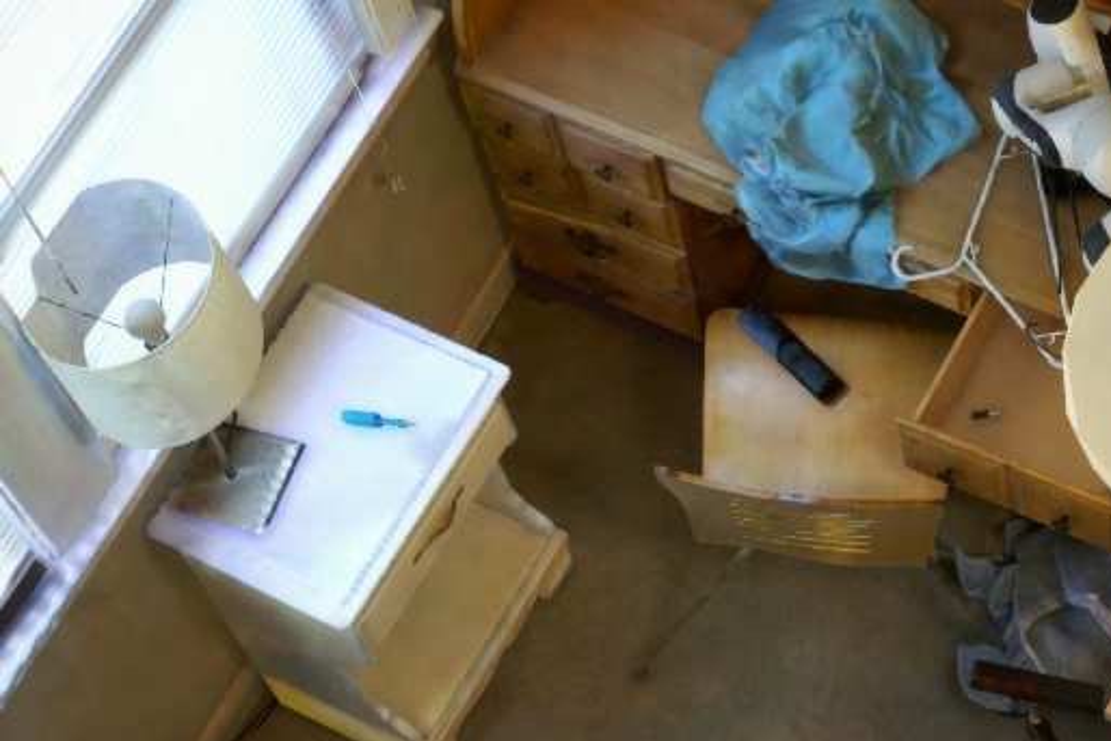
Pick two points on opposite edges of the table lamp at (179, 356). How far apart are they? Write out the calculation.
True size ≈ 27.4 cm
Edge pixels: (91, 423), (254, 300)
Apparent size = √((254 − 91)² + (423 − 300)²) = 204 px
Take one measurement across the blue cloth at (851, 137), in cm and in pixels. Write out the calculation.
True size ≈ 36.2 cm
Edge pixels: (718, 71), (924, 174)
Apparent size = √((924 − 718)² + (174 − 71)²) = 230 px
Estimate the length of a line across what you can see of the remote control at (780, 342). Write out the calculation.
True size ≈ 22.0 cm
Edge pixels: (745, 308), (839, 401)
Apparent size = √((839 − 745)² + (401 − 308)²) = 132 px
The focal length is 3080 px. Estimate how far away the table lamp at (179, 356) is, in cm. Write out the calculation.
Depth = focal length × true size ÷ apparent size = 3080 × 27.4 ÷ 204 = 413.7 cm
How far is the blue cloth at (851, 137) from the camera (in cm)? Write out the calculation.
Depth = focal length × true size ÷ apparent size = 3080 × 36.2 ÷ 230 = 484.8 cm
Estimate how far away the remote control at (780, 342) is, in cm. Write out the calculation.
Depth = focal length × true size ÷ apparent size = 3080 × 22.0 ÷ 132 = 513.3 cm
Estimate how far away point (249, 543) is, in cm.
451.3
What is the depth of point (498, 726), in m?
5.103
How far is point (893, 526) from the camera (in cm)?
441.6
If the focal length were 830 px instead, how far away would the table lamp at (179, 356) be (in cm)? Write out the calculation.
Depth = focal length × true size ÷ apparent size = 830 × 27.4 ÷ 204 = 111.5 cm
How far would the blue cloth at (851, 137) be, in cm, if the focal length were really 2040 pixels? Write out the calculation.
Depth = focal length × true size ÷ apparent size = 2040 × 36.2 ÷ 230 = 321.1 cm
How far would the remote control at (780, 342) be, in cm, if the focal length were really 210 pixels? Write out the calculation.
Depth = focal length × true size ÷ apparent size = 210 × 22.0 ÷ 132 = 35.0 cm
